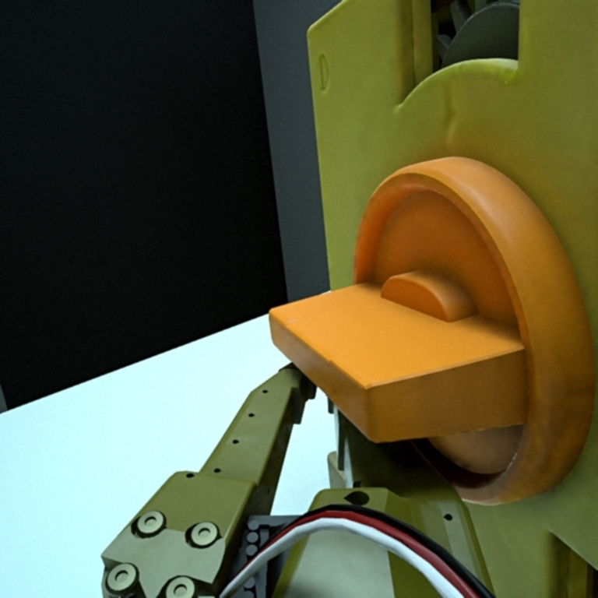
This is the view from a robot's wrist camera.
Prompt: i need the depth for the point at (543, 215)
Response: About 10.5 cm from the camera.

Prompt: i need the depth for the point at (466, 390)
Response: About 10.0 cm from the camera.

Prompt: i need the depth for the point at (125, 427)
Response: About 48.0 cm from the camera.

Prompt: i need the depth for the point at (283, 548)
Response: About 7.5 cm from the camera.

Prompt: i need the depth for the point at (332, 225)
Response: About 22.0 cm from the camera.

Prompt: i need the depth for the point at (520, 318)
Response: About 10.0 cm from the camera.

